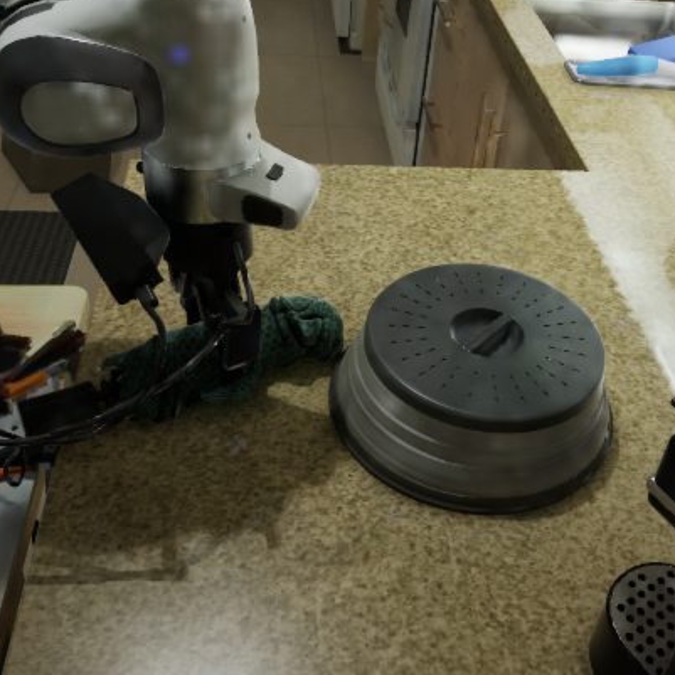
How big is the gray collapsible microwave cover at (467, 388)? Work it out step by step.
True span ≈ 24.4 cm
Edges: (328, 388), (605, 388)
Span in the image = 605 − 328 = 277 px
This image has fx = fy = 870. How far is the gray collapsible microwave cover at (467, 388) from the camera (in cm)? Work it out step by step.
Depth = focal length × true span / span in the image = 870 × 24.4 / 277 = 76.6 cm
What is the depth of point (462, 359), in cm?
72.8
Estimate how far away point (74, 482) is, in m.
0.68
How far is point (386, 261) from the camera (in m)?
0.97
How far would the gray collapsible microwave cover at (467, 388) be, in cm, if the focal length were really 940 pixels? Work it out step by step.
Depth = focal length × true span / span in the image = 940 × 24.4 / 277 = 82.8 cm
